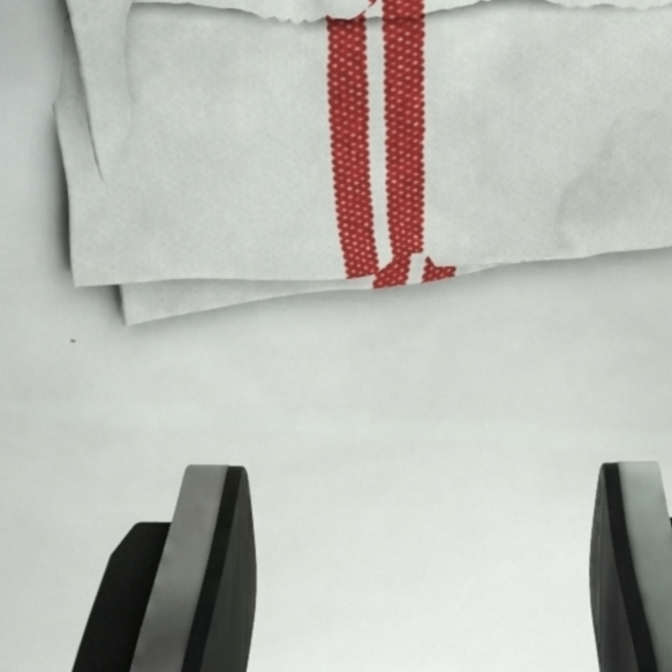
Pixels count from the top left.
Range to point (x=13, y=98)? Around 0.304 m.
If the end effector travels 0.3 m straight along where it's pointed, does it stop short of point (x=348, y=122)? No.
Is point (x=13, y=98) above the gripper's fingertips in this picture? Yes.
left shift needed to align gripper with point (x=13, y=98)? Yes.
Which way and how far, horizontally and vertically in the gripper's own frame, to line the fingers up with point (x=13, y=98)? It's 0.096 m left and 0.012 m down in the gripper's frame.
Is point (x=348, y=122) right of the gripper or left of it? Should be left.
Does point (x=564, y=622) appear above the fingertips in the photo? No.
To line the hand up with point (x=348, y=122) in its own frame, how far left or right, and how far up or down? To center point (x=348, y=122) on the tool axis, the gripper moves 0.019 m left and 0.026 m down.
